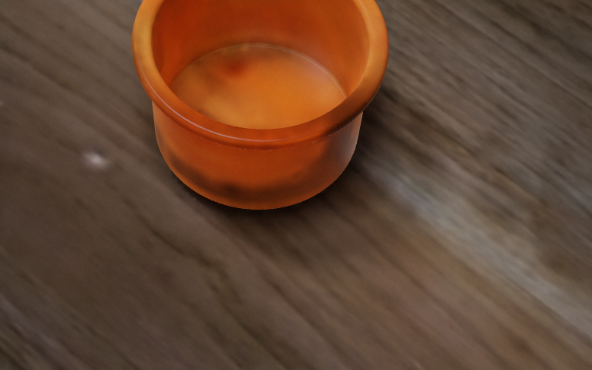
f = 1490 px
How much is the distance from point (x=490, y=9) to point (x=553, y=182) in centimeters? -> Roughly 5.7 cm.
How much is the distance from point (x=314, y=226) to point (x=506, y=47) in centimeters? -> Roughly 7.7 cm.
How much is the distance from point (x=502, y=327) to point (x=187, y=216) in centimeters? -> Roughly 8.1 cm.
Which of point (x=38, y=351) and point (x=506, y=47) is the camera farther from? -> Point (x=506, y=47).
